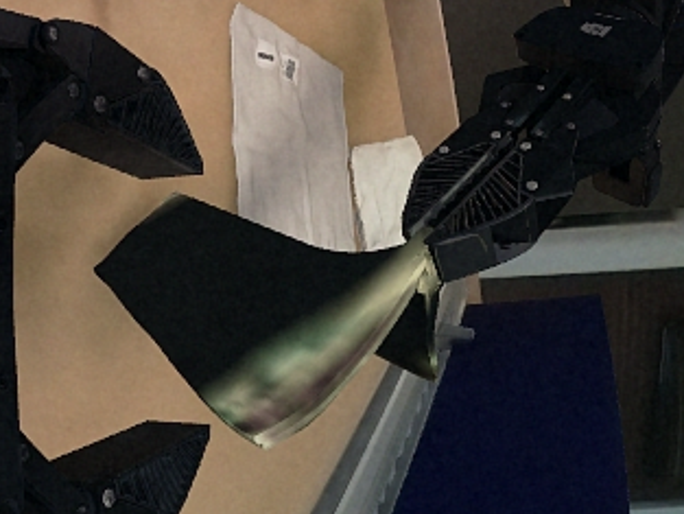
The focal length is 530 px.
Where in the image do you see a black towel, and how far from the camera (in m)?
(298,331), 0.193 m

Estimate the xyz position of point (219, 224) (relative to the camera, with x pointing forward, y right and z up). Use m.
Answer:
(0.253, -0.060, 0.016)

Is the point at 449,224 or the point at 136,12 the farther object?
the point at 136,12

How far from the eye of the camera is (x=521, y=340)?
95.4cm

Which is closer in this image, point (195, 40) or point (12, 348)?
point (12, 348)

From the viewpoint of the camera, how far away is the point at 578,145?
0.208 metres

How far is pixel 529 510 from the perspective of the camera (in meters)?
0.568

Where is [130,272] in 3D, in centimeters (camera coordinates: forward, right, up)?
(25.2, -10.8, -0.8)

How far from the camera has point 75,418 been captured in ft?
1.060

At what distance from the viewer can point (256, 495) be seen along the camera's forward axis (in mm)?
517

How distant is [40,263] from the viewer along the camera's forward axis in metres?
0.309

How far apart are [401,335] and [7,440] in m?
0.187

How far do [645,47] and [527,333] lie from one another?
0.832 meters

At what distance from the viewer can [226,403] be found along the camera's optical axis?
0.179 m

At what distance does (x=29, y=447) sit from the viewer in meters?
0.087

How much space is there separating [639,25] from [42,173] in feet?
1.211

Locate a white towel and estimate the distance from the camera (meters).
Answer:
(278, 125), 0.591 meters

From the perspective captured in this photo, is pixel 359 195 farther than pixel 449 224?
Yes

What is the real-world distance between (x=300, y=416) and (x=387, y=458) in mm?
597
